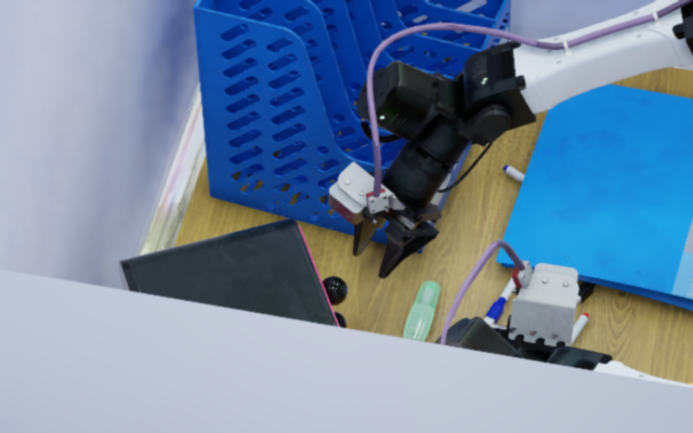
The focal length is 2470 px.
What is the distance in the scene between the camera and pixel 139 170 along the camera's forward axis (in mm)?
2763

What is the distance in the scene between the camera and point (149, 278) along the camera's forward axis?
8.337ft

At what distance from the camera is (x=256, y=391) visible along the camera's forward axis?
1.64m

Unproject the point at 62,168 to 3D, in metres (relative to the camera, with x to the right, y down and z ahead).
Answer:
(-0.281, -0.048, 2.447)

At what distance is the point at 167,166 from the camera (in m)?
2.90

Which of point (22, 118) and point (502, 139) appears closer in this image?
point (22, 118)

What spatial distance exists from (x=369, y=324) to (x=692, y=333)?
1.164 ft

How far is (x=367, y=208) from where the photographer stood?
2.52 metres

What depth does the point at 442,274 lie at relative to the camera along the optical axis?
277.7 cm

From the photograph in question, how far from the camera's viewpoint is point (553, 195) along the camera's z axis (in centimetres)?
281.9

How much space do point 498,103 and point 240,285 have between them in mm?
322

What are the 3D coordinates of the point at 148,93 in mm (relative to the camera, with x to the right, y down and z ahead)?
(-220, -137, 2752)

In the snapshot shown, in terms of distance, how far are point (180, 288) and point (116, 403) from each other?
2.768 feet

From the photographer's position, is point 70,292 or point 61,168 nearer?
point 70,292

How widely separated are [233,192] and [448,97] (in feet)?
1.26

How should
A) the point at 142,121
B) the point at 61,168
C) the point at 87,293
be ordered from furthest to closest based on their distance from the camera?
the point at 142,121 > the point at 61,168 > the point at 87,293

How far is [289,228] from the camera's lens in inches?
101.62
